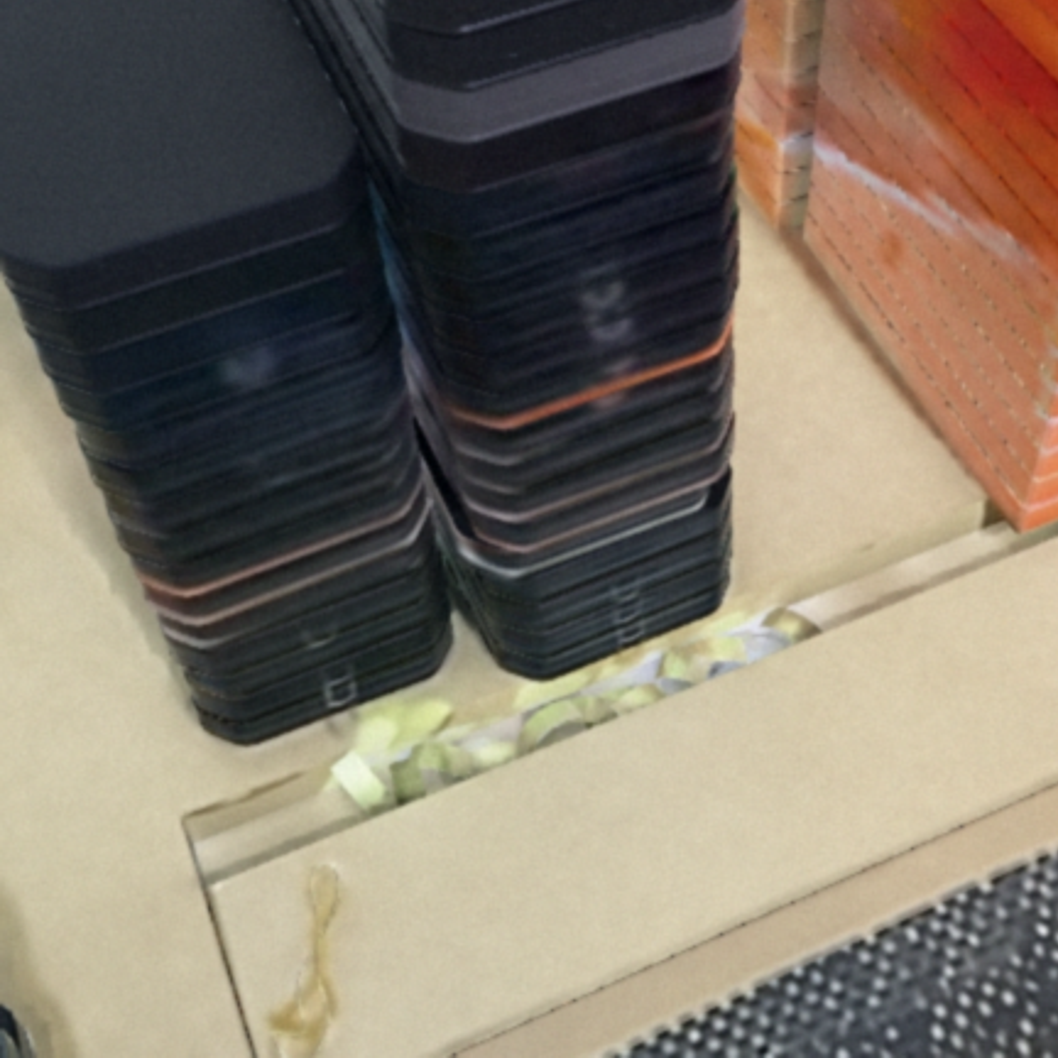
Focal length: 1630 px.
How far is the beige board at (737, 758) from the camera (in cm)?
53.6
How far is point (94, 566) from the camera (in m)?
0.566
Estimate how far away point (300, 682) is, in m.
0.504
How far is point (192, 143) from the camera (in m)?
0.380
